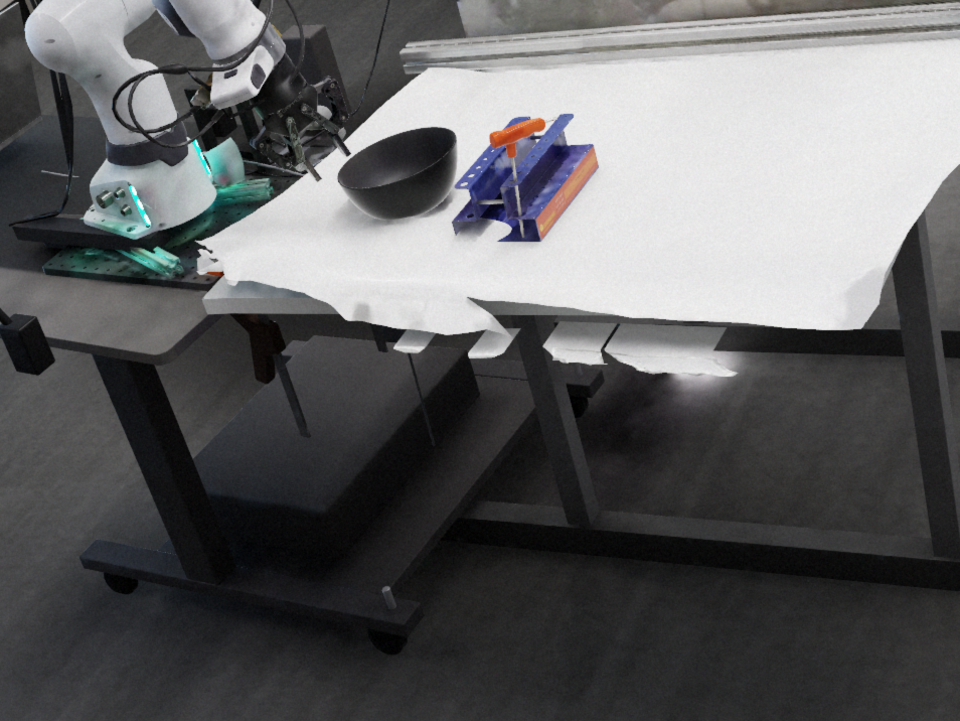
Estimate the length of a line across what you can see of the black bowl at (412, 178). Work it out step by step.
Actual span ≈ 15.7 cm
Opposite edges: (346, 195), (457, 157)
Span in pixels = √((457 − 346)² + (195 − 157)²) = 117 px
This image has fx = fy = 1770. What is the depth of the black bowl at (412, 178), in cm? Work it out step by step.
Distance = focal length × actual span / span in pixels = 1770 × 15.7 / 117 = 237.5 cm
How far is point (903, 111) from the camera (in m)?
2.232
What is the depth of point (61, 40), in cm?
245.9
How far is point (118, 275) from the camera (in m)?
2.680
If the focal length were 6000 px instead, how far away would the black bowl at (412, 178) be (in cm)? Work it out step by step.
Distance = focal length × actual span / span in pixels = 6000 × 15.7 / 117 = 805.1 cm
